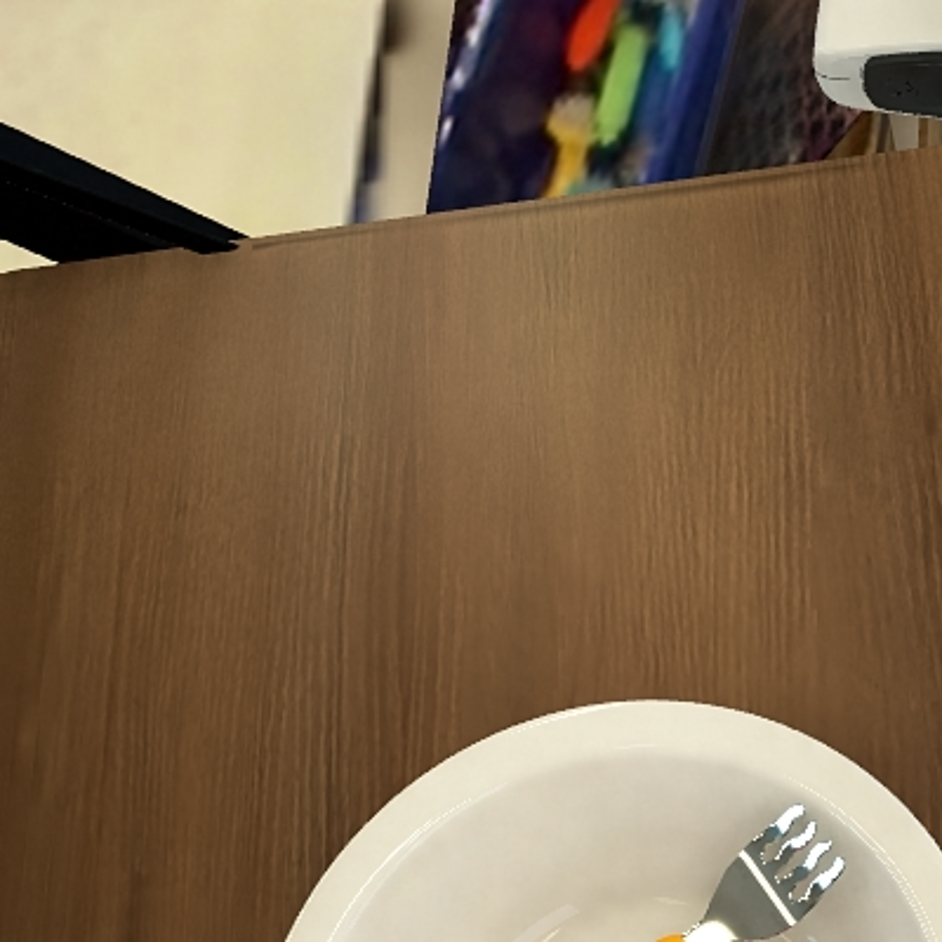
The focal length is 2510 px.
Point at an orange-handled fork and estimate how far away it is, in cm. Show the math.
Location: (754, 896)
Edges: (725, 868), (786, 930)
Span in the image = sqrt((786 - 725)^2 + (930 - 868)^2) = 87 px
True span ≈ 2.5 cm
Distance from the camera = focal length * true span / span in the image = 2510 * 2.5 / 87 = 72.1 cm
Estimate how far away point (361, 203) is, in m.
1.771
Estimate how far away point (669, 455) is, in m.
0.838
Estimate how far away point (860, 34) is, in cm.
54.5
